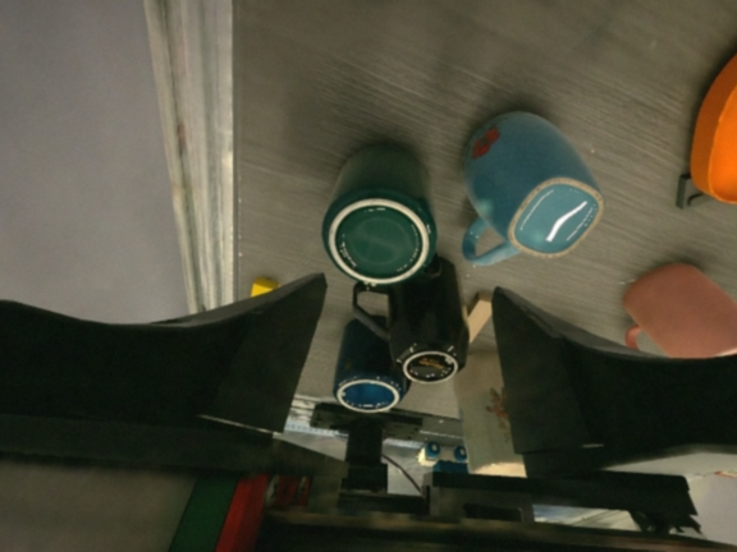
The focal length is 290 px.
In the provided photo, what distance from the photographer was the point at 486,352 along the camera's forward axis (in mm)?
394

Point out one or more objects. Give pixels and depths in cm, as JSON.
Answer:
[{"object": "toy brick car", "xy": [430, 452], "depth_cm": 55.8}, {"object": "black mug", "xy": [438, 337], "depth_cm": 22.9}, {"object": "blue mug", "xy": [502, 159], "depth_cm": 17.4}, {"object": "dark green mug", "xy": [388, 216], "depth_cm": 19.2}]

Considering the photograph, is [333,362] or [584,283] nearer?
[584,283]

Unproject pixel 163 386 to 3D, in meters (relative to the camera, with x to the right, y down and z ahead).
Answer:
(-0.041, 0.023, 0.069)

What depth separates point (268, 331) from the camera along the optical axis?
10.2 cm

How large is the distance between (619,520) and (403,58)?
1528 mm

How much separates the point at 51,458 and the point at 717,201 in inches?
16.49

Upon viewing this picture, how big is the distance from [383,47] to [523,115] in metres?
0.111

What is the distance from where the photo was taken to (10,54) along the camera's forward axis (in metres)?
0.190

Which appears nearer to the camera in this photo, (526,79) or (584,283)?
(526,79)

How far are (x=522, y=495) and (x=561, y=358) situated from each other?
35 millimetres

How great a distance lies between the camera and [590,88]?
19.2 cm

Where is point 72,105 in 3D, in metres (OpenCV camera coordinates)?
(-0.192, -0.115, 0.229)

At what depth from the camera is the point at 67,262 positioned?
260 millimetres

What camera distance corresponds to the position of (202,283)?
451 millimetres

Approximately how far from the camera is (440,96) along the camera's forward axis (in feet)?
0.699

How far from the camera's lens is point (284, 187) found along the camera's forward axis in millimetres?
278

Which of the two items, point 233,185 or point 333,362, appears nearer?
point 233,185
